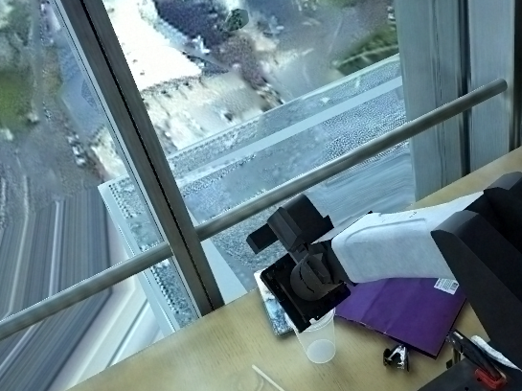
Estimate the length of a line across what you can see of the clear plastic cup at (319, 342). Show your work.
Actual size ≈ 6.6 cm
Edges: (302, 347), (335, 338)
Size in the image = √((335 − 302)² + (347 − 338)²) = 34 px
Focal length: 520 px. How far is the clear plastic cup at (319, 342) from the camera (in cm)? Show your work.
Distance from the camera = focal length × actual size / size in the image = 520 × 6.6 / 34 = 100.9 cm
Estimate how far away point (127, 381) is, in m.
1.115
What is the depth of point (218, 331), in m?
1.172
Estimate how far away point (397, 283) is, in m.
1.131
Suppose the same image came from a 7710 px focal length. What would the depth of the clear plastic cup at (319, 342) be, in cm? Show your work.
Distance from the camera = focal length × actual size / size in the image = 7710 × 6.6 / 34 = 1496.6 cm
